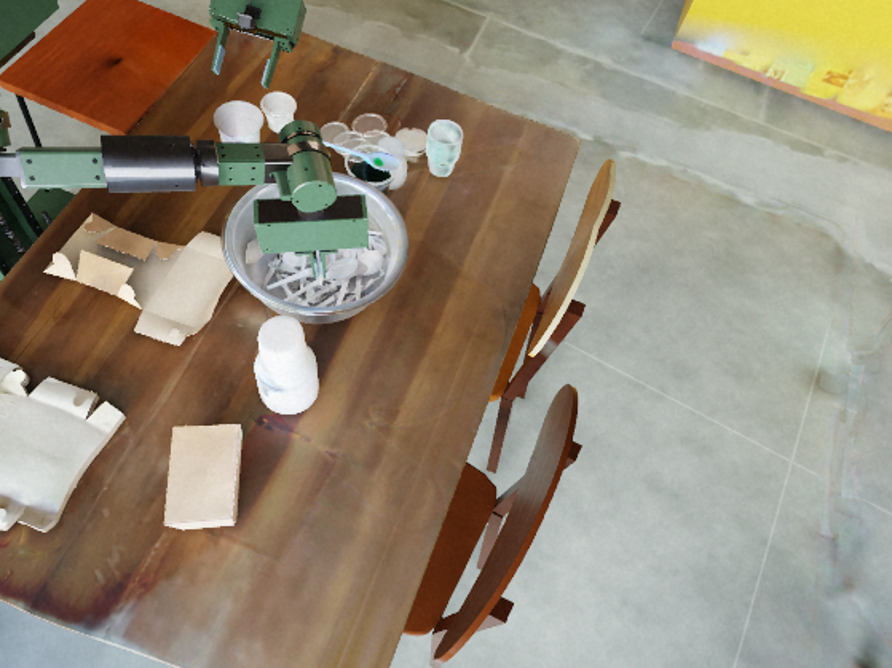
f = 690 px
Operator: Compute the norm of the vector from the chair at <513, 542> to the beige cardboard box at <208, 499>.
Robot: 44.5 cm
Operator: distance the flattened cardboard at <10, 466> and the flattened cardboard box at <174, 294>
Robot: 36.8 cm
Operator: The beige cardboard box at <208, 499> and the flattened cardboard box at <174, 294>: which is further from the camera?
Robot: the flattened cardboard box
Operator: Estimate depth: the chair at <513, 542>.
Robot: 99.4 cm
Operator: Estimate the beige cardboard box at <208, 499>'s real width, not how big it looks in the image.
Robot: 10.0 cm
